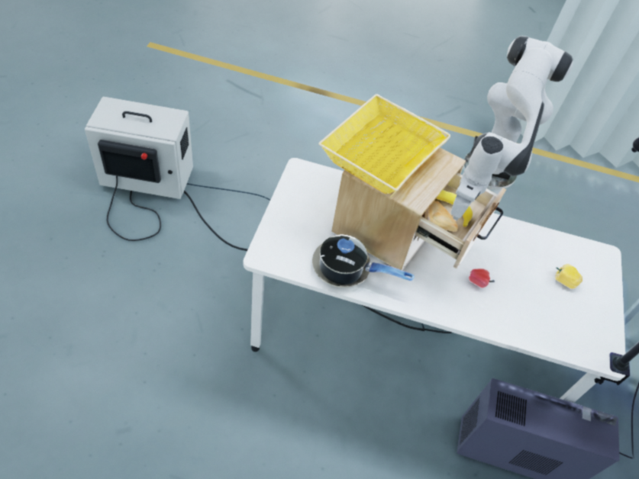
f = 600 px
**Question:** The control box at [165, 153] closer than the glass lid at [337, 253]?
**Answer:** No.

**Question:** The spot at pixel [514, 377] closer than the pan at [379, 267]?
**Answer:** No.

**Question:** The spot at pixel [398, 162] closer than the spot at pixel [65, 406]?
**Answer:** Yes.

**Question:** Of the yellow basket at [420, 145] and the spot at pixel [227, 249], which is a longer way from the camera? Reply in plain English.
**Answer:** Measured from the camera, the farther of the yellow basket at [420, 145] and the spot at pixel [227, 249] is the spot at pixel [227, 249].

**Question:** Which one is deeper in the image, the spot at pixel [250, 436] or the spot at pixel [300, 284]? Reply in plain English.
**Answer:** Looking at the spot at pixel [300, 284] and the spot at pixel [250, 436], the one further back is the spot at pixel [250, 436].

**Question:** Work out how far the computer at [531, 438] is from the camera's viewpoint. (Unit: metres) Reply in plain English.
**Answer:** The distance from the camera to the computer at [531, 438] is 2.31 meters.

